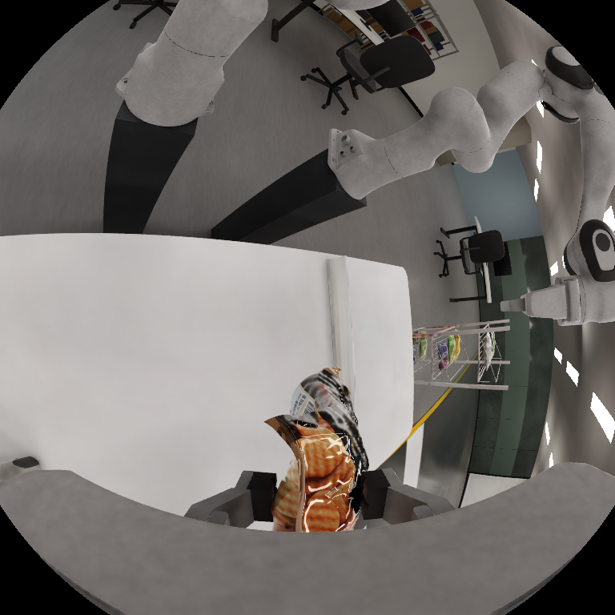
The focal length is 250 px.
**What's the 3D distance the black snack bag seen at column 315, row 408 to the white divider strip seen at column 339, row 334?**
348 millimeters

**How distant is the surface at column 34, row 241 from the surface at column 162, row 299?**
195 millimeters

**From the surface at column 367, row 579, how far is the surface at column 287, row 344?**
403 millimeters

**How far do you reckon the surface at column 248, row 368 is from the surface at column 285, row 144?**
1650 millimeters

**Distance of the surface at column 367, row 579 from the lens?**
29 millimeters

